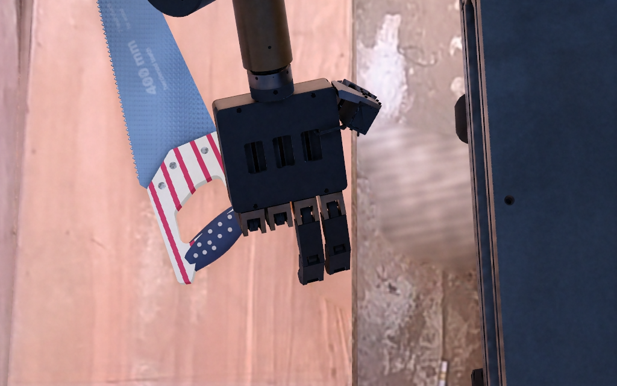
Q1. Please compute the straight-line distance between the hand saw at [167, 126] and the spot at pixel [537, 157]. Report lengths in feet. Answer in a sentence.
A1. The straight-line distance between the hand saw at [167, 126] and the spot at pixel [537, 157] is 1.6 ft.

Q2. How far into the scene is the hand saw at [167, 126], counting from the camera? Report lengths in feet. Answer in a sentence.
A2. Relative to the camera, the hand saw at [167, 126] sits at a depth of 4.3 ft.

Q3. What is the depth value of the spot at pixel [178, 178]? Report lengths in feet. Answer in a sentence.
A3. The spot at pixel [178, 178] is at a depth of 4.2 ft.

